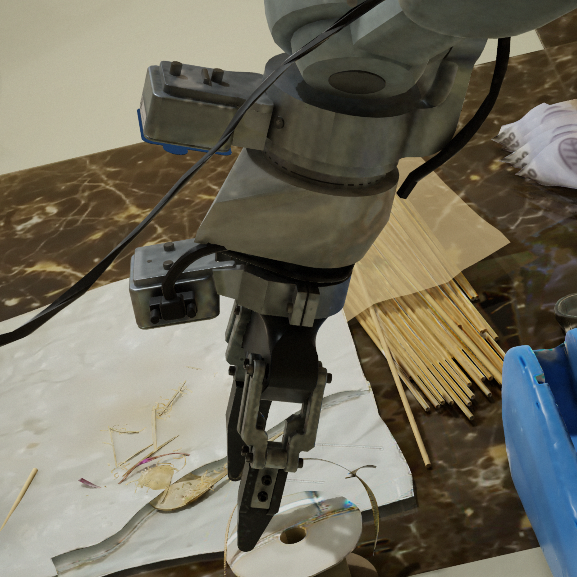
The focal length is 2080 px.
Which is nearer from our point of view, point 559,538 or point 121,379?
point 559,538

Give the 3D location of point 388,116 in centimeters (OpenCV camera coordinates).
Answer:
(4.6, -8.0, 96.3)

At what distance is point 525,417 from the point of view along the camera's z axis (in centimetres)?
112.2

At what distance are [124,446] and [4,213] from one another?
1.205 ft

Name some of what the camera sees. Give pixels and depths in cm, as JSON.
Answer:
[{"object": "bamboo stick", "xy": [480, 355], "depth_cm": 128.2}]

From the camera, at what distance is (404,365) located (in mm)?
1303

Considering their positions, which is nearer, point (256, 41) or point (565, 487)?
point (565, 487)

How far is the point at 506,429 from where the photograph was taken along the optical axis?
1181 mm

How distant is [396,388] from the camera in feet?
4.242

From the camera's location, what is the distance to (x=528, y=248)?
140.1cm

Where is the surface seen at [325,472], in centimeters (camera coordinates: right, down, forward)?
(2.2, 10.9, 122.5)

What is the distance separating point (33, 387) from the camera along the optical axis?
4.499ft

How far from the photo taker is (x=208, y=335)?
137.6 centimetres

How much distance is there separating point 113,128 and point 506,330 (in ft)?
1.605

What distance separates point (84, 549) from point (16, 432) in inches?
5.64

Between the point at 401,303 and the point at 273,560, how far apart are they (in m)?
0.307

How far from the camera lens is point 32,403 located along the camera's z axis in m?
1.357

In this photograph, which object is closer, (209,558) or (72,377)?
(209,558)
